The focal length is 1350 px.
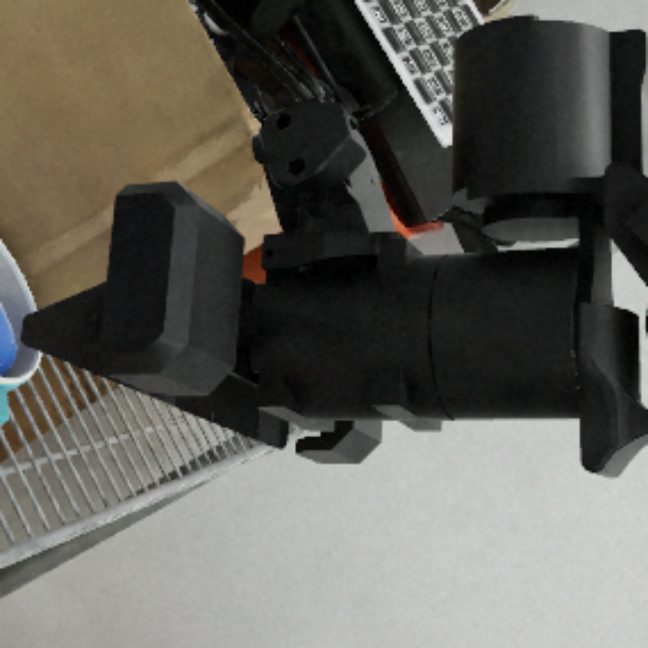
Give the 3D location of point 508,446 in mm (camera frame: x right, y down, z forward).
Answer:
(168, 112, 1254)

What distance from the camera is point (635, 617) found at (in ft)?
4.056

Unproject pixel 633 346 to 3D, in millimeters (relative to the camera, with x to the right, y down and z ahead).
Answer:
(98, 7, 437)

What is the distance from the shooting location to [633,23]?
1198 mm

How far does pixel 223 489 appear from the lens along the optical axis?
4.360 ft

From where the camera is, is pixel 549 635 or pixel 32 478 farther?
pixel 32 478

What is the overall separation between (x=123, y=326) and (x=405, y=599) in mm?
930

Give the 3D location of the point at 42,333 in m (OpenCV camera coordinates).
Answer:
(-0.103, 0.003, 0.488)

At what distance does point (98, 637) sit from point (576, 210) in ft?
3.432

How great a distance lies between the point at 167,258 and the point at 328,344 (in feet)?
0.238

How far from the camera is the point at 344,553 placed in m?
1.302

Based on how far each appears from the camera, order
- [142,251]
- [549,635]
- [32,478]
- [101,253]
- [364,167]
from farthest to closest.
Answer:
[32,478], [549,635], [101,253], [364,167], [142,251]

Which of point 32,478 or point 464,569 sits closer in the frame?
point 464,569

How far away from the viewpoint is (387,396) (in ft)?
1.458

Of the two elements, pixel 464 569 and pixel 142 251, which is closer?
pixel 142 251

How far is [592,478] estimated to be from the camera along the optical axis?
1.237 metres

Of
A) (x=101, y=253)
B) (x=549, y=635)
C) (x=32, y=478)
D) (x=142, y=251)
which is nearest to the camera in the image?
(x=142, y=251)

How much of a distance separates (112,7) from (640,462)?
2.244 feet

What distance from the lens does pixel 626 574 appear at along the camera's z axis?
1.235 metres

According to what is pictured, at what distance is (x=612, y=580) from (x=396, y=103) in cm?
50.3

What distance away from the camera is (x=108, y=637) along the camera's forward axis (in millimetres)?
1373

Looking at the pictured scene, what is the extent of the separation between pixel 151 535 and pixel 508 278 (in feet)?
3.184

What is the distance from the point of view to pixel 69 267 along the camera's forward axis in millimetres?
770
